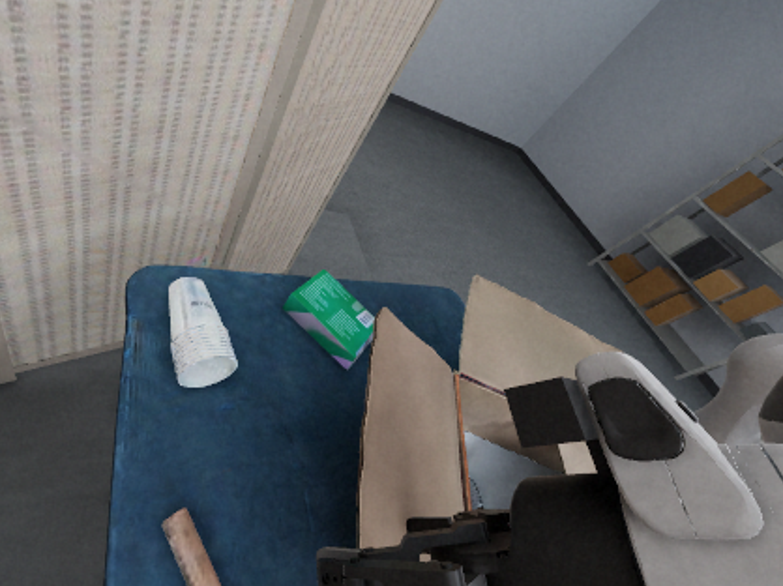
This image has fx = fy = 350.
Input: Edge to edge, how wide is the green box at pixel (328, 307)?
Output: About 103 millimeters.
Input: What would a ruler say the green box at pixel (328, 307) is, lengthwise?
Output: About 148 millimeters.
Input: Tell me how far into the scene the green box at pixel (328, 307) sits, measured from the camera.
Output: About 595 millimeters.
